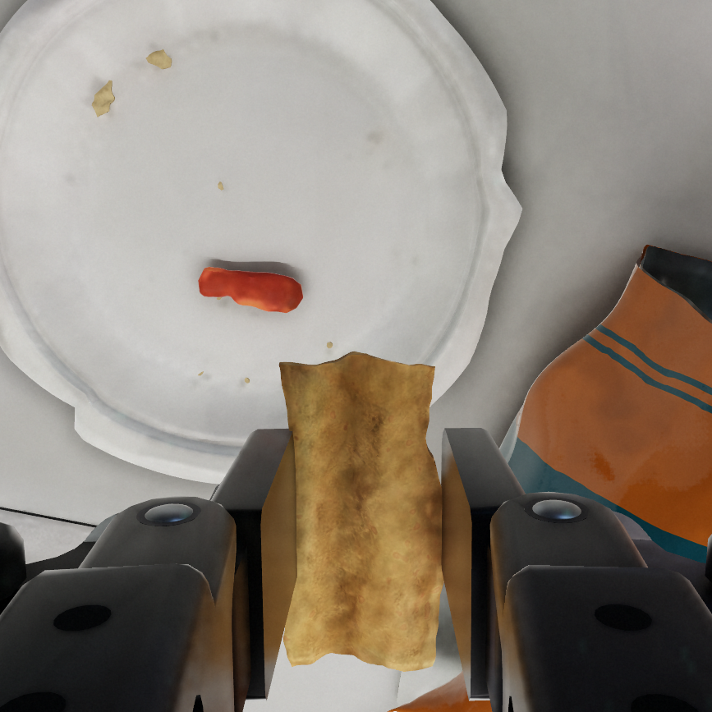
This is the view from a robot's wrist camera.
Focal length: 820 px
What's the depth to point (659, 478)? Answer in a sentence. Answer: The distance from the camera to point (659, 478) is 17.2 cm.
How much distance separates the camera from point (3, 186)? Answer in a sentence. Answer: Point (3, 186) lies at roughly 22.0 cm from the camera.
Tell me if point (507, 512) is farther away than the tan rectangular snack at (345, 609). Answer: No.
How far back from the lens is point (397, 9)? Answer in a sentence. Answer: The z-distance from the camera to point (397, 9) is 21.0 cm.
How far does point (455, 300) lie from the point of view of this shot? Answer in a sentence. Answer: Point (455, 300) sits 22.5 cm from the camera.
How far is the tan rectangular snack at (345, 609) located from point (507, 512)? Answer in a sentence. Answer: The straight-line distance between the tan rectangular snack at (345, 609) and point (507, 512) is 5.7 cm.
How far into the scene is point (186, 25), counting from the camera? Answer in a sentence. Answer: The depth of point (186, 25) is 22.1 cm.
